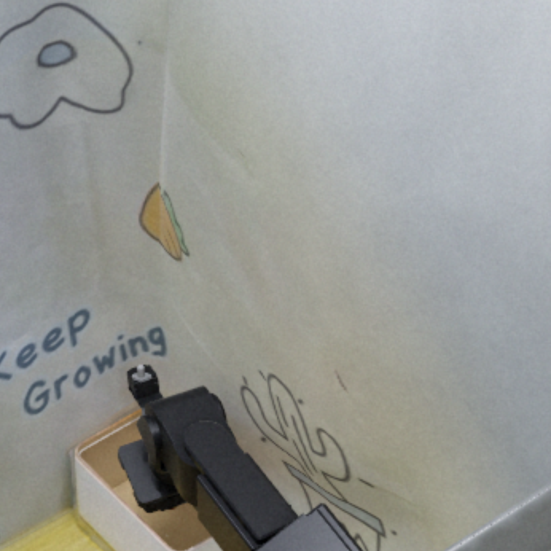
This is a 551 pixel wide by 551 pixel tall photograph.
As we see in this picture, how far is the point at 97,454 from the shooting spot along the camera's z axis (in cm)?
243.6

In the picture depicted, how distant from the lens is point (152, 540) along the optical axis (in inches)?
91.81

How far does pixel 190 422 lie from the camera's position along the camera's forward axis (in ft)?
7.281

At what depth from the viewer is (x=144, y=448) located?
2328 mm

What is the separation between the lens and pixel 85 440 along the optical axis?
2.411 meters

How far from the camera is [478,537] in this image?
72.7cm

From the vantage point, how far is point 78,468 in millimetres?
2402

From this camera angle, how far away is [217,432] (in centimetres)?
219.6
